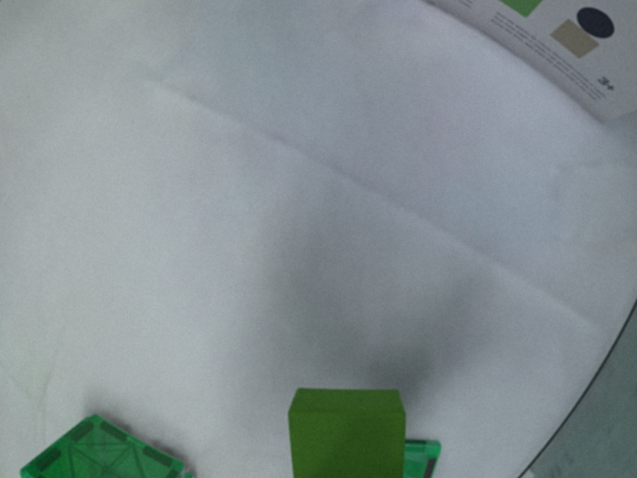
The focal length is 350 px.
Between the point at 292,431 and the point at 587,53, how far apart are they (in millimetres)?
185

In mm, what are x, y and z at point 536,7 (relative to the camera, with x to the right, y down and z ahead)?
(90, -103, 105)

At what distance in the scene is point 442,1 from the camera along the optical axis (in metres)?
0.142

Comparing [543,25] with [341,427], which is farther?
[543,25]

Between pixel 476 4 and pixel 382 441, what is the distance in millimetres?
184

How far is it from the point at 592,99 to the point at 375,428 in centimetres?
18.4

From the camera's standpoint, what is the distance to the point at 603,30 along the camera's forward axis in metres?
0.088

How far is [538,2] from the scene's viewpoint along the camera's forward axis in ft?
0.332

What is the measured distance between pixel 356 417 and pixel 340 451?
0.011 metres

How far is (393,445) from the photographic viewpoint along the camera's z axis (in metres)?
0.074

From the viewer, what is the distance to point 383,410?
0.076m

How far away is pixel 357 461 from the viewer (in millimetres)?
75

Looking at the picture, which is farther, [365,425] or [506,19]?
[506,19]

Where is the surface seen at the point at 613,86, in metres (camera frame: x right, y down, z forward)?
(0.136, -0.076, 0.110)

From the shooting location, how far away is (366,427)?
0.246ft

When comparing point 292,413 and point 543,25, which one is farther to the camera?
point 543,25

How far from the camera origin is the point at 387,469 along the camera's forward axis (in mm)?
75
